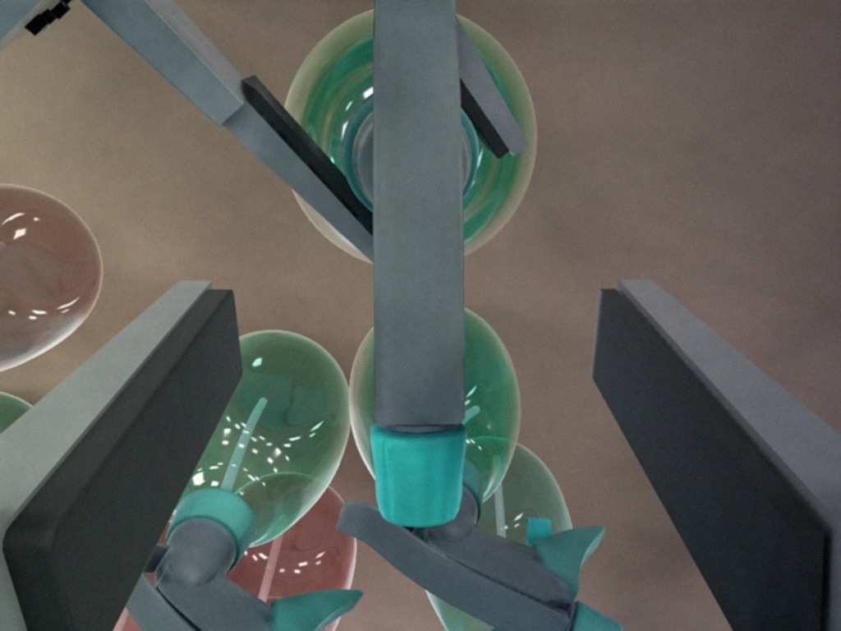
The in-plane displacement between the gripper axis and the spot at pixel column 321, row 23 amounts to 0.04 m left and 0.05 m up.
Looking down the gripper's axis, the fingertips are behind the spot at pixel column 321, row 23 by 0.28 m.
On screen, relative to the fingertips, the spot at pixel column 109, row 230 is higher.
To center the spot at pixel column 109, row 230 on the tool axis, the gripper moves 0.16 m left and 0.06 m down.
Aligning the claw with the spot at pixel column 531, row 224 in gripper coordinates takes 0.07 m right and 0.06 m down.
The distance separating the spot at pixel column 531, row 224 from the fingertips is 0.28 m.
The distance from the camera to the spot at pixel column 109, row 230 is 0.35 m.
